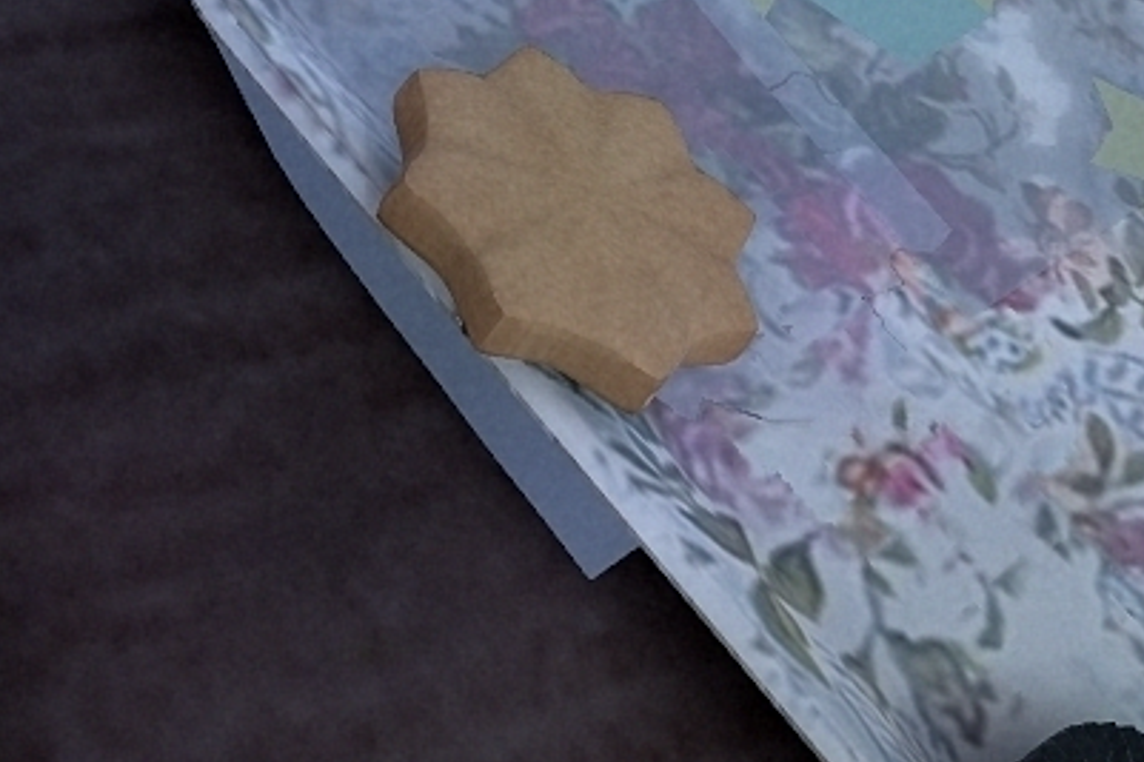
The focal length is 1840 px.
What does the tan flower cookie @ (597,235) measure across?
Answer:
Roughly 1.6 inches.
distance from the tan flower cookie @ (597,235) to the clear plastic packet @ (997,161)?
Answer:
Roughly 2.7 inches.
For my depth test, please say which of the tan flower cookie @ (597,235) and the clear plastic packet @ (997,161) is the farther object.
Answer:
The clear plastic packet, I'd say.
